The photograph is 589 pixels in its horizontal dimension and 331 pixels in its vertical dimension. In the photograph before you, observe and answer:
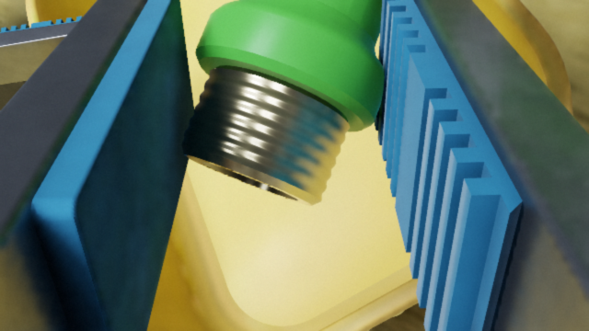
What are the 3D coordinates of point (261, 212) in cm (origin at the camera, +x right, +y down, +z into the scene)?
(-1.4, 2.0, 24.4)

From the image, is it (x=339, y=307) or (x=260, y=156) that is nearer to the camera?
(x=260, y=156)

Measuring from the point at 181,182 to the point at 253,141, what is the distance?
0.012 m

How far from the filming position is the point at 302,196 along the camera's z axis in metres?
0.074

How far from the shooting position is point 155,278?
61 mm

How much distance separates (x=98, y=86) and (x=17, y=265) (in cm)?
2.1

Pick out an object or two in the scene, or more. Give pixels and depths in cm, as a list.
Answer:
- green faucet (273,107): 7.1 cm

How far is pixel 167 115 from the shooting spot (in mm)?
69

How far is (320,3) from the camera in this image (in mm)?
73

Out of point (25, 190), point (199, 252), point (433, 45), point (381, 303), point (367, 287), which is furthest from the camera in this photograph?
point (199, 252)

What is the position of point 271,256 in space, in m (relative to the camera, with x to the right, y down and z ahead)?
(-0.009, 0.036, 0.235)

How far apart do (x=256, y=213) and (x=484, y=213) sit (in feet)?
0.679

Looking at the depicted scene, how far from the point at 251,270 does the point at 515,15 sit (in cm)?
13.7

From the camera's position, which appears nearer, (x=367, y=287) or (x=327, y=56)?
(x=327, y=56)

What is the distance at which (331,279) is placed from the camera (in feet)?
0.723

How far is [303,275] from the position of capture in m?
0.226

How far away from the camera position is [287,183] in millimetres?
72

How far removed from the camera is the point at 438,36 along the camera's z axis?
0.061m
